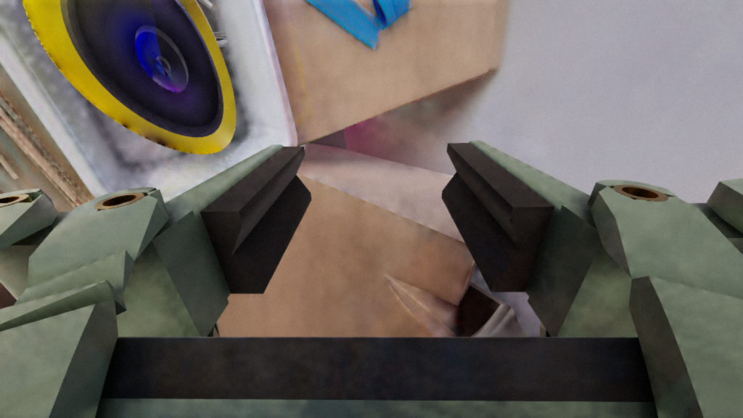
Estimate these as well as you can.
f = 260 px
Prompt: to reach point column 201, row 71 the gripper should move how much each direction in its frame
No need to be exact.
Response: Should be 0.11 m left, 0.03 m up and 0.08 m forward.

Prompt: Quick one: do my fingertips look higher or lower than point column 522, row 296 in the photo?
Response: In the photo, the fingertips appear higher than point column 522, row 296.

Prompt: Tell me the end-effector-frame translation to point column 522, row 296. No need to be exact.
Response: Measured from the fingertips in gripper coordinates, point column 522, row 296 lies 0.10 m right, 0.10 m down and 0.03 m forward.

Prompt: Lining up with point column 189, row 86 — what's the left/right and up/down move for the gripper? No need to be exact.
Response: 0.11 m left and 0.03 m up in the gripper's frame.

